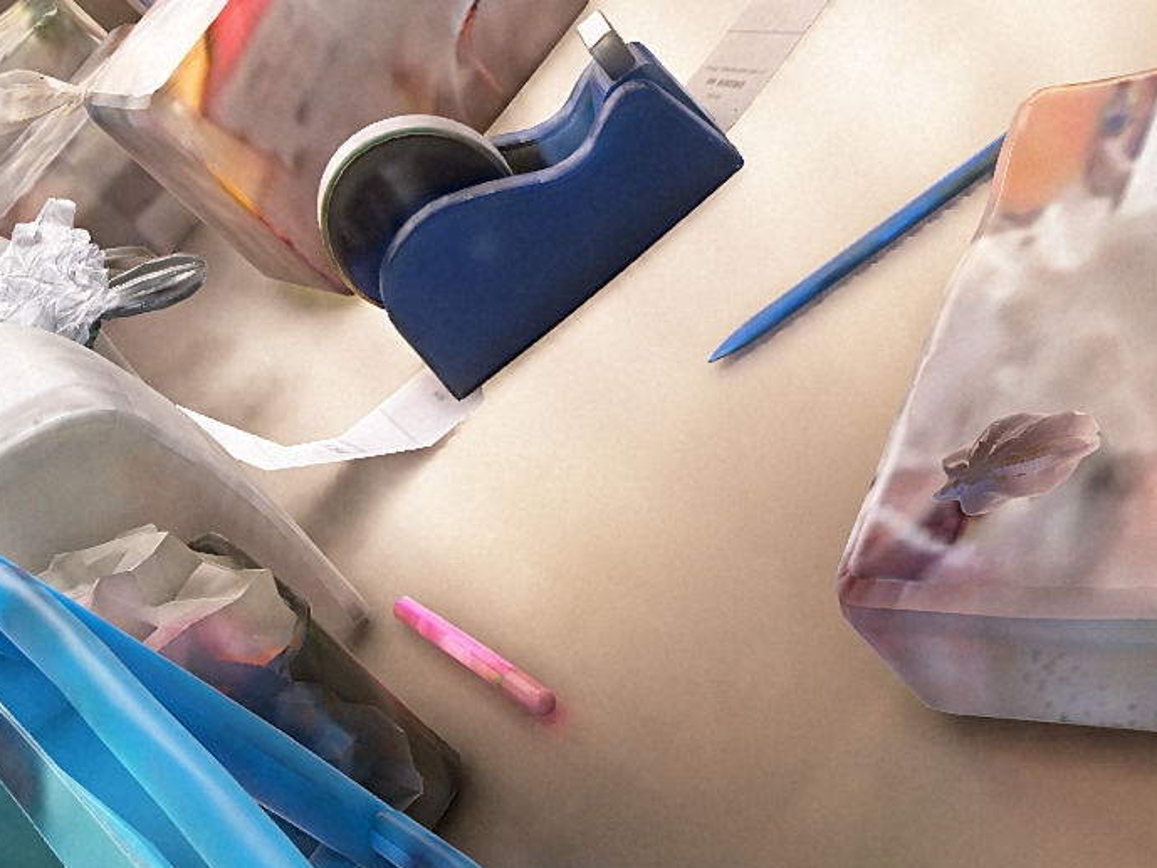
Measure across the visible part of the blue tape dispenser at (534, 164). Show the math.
Real size ≈ 15.4 cm
Opposite edges: (369, 302), (659, 60)
Size in the image = √((659 - 369)² + (302 - 60)²) = 378 px
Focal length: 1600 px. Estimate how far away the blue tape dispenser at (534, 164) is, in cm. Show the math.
Depth = focal length × real size / size in the image = 1600 × 15.4 / 378 = 65.2 cm
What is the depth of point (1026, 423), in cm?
33.3
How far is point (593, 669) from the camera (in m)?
0.529
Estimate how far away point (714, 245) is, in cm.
63.1
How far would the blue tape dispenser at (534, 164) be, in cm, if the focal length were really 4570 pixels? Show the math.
Depth = focal length × real size / size in the image = 4570 × 15.4 / 378 = 186.2 cm
